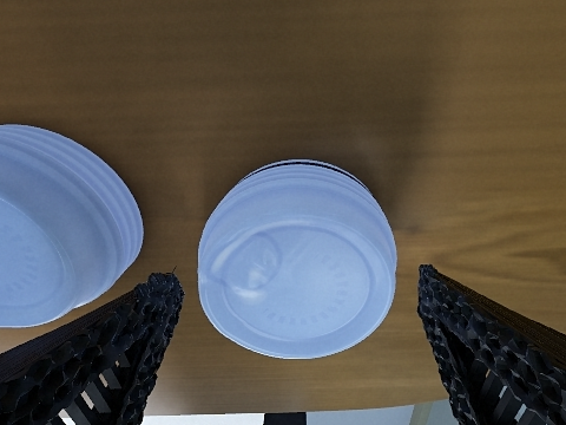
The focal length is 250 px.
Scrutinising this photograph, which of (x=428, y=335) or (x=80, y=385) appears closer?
(x=80, y=385)

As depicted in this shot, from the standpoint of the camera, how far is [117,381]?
0.259ft

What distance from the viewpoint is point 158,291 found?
0.296 ft

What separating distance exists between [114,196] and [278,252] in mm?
77

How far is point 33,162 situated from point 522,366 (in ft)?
0.495

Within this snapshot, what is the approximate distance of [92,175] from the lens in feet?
0.351

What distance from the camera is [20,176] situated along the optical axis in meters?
0.092

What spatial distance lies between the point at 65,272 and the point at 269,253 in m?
0.079

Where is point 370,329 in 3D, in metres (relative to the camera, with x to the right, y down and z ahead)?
(0.036, 0.045, 0.097)

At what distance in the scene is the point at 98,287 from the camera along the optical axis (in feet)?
0.392

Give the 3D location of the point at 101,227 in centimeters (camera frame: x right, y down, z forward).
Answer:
(-6.9, 0.5, 10.5)

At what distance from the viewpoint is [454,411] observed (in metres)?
0.074

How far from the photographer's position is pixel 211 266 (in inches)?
3.38

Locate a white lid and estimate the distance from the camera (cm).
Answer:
[323, 266], 8.9 cm

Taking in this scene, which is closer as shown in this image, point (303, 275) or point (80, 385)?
point (80, 385)

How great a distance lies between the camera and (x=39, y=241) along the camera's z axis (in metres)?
0.099

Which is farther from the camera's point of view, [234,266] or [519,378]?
[234,266]

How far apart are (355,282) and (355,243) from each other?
18 mm
